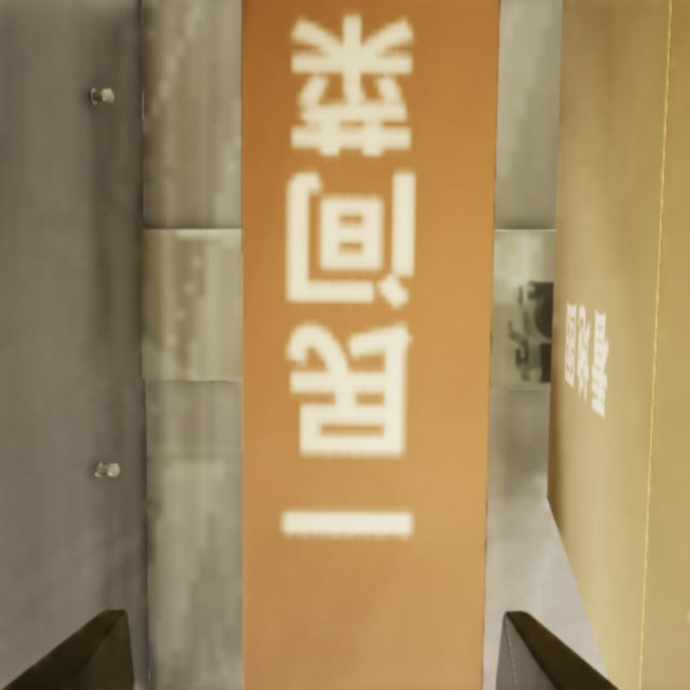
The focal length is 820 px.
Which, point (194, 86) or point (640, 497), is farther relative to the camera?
point (194, 86)

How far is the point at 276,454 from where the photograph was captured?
13.5cm

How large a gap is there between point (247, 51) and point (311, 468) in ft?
0.22

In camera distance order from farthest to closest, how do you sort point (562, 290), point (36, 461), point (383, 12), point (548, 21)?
point (548, 21) > point (36, 461) > point (562, 290) > point (383, 12)

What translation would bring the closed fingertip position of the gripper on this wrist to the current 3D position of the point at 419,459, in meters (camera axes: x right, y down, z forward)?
(0.016, -0.021, 0.026)

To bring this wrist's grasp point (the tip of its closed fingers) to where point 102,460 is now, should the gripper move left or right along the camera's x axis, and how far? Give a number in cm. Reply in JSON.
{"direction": "left", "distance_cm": 10.3}

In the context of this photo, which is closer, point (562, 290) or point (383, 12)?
point (383, 12)

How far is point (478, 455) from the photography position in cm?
13.5

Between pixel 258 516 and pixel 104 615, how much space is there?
0.04 metres

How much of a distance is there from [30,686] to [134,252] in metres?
0.33

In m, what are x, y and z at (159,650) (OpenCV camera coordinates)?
(-0.095, 0.157, 0.422)

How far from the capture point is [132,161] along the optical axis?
0.39 m

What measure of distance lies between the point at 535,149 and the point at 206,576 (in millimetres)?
262

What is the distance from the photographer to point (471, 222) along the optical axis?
0.13m

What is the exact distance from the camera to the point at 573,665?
8.8cm

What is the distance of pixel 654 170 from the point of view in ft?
0.45

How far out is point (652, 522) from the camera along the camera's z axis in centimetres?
13.6

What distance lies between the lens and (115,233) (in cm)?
37.1

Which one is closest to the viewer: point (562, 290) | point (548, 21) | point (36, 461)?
point (562, 290)

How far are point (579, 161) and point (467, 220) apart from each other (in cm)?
11.7

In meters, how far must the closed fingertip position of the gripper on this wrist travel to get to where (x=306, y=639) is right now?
0.03

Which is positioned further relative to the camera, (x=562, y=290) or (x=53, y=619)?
(x=53, y=619)

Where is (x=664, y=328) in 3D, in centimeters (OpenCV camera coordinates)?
(5.2, -0.3, 13.3)

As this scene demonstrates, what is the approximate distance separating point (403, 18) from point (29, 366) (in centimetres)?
21.6

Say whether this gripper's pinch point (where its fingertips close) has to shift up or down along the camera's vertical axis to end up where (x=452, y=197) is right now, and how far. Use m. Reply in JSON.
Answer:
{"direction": "up", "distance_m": 0.064}

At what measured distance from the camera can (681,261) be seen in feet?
0.43

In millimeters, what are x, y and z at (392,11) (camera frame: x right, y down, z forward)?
(7, -52, 129)
